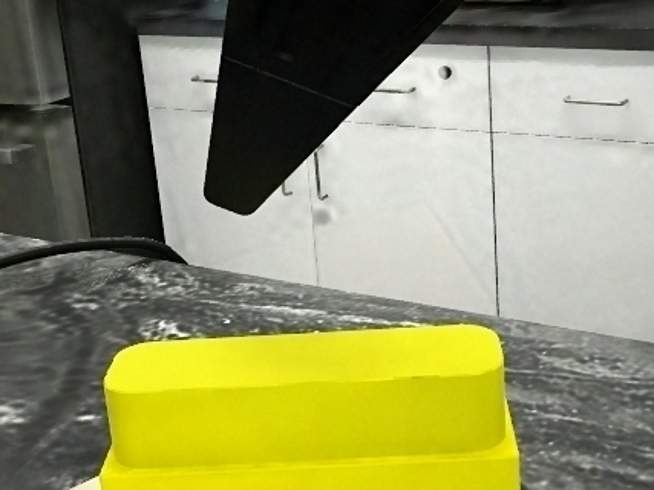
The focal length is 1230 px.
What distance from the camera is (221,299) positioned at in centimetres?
64.6

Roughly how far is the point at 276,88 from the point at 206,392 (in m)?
0.07

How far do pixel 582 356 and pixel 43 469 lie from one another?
23.8cm

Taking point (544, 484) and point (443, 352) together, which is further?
point (544, 484)

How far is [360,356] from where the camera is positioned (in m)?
0.28

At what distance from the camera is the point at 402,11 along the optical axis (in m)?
0.23

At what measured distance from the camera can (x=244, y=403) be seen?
275 mm

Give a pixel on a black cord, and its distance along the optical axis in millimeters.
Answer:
(109, 242), 699 millimeters

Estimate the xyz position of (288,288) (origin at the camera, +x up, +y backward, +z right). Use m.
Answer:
(-0.023, -0.653, -0.020)

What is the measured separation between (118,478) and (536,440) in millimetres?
239

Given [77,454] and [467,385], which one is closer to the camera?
[467,385]

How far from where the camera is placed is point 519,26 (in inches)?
81.76

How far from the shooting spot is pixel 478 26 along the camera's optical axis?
2118 mm

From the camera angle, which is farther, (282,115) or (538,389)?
(538,389)

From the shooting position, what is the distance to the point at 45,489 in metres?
0.47

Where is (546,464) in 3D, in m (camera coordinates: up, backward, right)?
(-0.083, -0.462, 0.082)

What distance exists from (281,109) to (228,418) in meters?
0.07

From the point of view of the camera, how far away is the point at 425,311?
0.61 m
